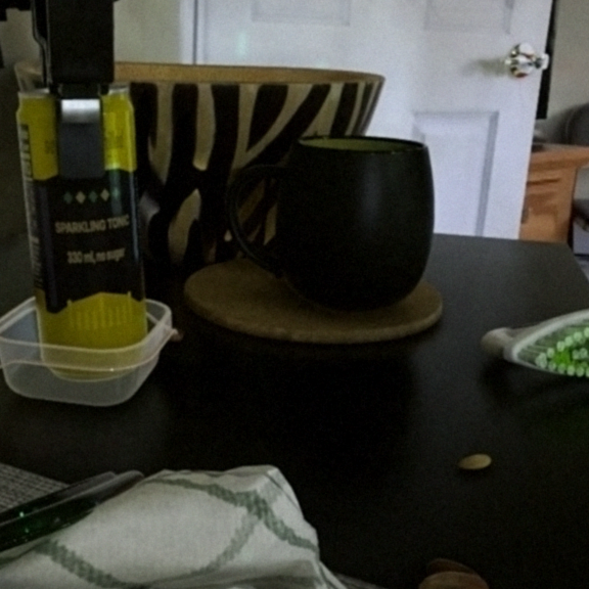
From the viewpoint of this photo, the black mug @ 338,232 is 50.1 cm away.
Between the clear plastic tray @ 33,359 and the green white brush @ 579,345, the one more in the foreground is the clear plastic tray.
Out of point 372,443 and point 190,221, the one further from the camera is point 190,221.
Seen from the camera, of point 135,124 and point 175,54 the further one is point 175,54.
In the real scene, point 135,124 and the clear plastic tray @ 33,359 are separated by 23.2 cm, point to point.
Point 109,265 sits 39.6 cm from the camera.
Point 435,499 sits 34.9 cm from the camera.
